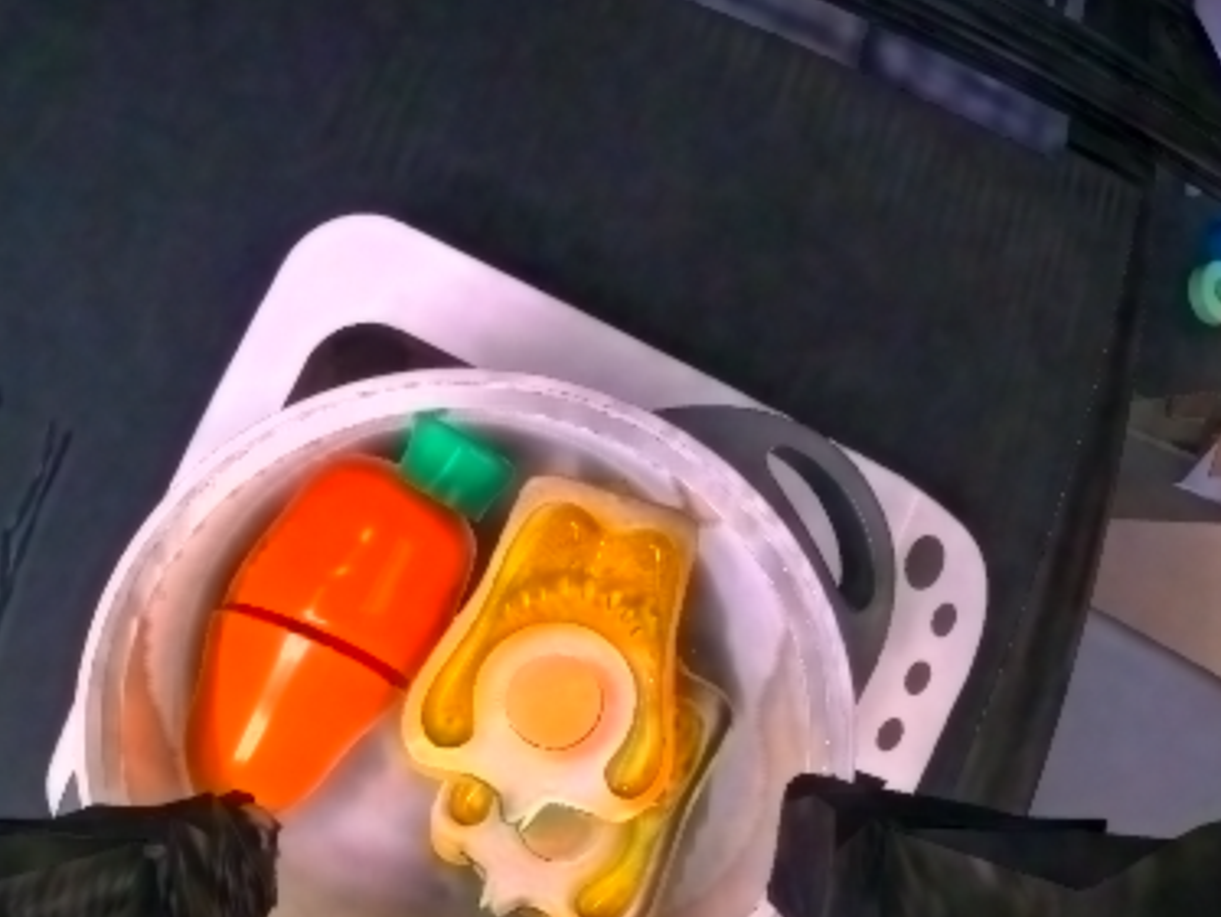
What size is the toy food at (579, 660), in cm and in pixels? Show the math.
Real size ≈ 5.6 cm
Edges: (499, 800), (669, 506)
Apparent size = √((669 - 499)² + (800 - 506)²) = 340 px
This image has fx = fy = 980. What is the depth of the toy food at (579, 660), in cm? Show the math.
Distance from the camera = focal length × real size / apparent size = 980 × 5.6 / 340 = 16.1 cm
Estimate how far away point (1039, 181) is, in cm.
25.2
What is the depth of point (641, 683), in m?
0.16
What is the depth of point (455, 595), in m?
0.16
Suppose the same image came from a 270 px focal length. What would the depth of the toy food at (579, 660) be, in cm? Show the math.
Distance from the camera = focal length × real size / apparent size = 270 × 5.6 / 340 = 4.4 cm
